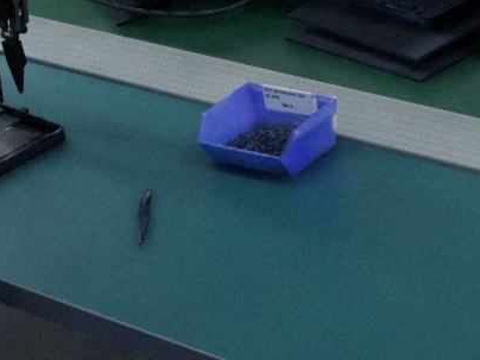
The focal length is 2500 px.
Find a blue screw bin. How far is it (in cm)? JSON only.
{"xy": [251, 100], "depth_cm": 252.6}
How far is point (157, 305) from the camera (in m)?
2.262
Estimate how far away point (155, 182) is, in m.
2.486
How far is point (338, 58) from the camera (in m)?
2.701
